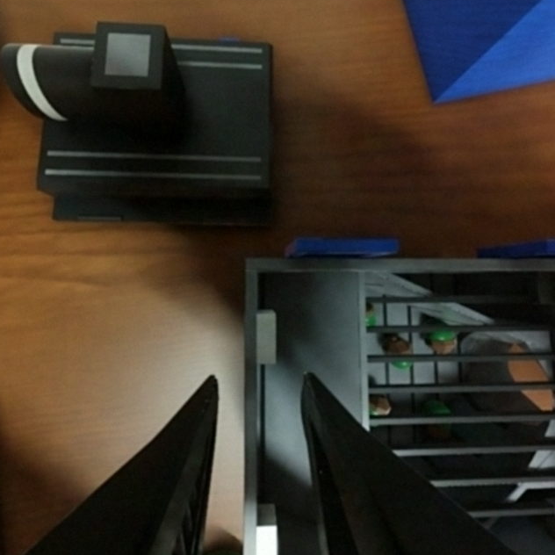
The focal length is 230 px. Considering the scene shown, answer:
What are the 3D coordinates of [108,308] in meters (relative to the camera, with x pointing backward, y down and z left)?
(-0.140, 0.019, 0.110)

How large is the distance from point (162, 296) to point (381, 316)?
138mm

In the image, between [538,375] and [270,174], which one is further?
[538,375]

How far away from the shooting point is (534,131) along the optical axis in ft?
0.576

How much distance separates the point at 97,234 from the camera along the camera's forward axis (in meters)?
0.138

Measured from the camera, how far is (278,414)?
113 millimetres

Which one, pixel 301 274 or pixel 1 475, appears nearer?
pixel 301 274

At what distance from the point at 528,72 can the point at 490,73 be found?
0.119ft

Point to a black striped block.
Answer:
(107,161)

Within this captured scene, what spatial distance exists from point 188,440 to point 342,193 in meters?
0.157

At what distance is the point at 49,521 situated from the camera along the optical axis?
0.453 ft

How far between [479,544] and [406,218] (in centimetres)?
16.3

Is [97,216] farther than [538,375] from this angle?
No

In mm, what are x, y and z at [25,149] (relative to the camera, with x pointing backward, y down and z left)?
(-130, -86, 168)

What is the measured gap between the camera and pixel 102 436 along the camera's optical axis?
14.1 centimetres

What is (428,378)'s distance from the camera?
0.488 ft

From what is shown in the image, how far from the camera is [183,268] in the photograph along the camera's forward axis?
145 mm

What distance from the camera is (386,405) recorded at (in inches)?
5.22
